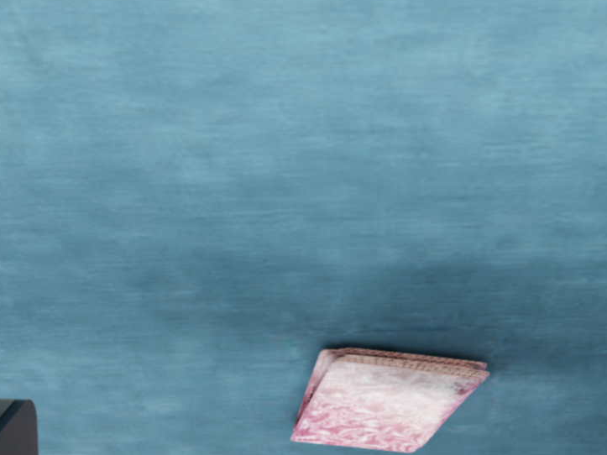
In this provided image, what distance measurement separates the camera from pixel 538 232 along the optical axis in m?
0.302

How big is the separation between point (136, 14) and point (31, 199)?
89mm

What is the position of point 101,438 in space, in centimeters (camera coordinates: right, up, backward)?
(-9.5, -9.9, -47.0)

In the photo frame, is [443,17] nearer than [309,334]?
Yes

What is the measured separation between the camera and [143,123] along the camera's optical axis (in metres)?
0.265

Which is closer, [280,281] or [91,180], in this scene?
[91,180]

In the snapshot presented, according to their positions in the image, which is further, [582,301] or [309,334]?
[309,334]

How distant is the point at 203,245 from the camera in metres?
0.317

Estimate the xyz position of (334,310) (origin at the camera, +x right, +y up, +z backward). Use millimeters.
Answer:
(11, -29, -351)

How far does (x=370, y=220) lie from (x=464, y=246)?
3.3cm

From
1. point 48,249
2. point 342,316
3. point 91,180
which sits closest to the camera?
point 91,180

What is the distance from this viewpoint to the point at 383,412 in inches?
16.12

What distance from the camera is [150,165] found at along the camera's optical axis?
0.922ft

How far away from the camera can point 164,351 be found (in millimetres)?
385

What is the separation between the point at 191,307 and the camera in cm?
35.3

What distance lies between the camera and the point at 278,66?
0.799 ft

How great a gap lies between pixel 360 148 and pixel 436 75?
0.035 metres

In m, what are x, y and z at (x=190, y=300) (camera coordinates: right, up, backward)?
(-0.039, -0.026, -0.349)

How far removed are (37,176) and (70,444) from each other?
0.226 meters

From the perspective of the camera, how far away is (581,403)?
414mm

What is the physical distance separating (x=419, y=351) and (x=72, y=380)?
0.144 meters

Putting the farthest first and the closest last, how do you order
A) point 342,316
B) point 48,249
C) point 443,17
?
point 342,316, point 48,249, point 443,17

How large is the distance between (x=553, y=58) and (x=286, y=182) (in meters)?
0.085
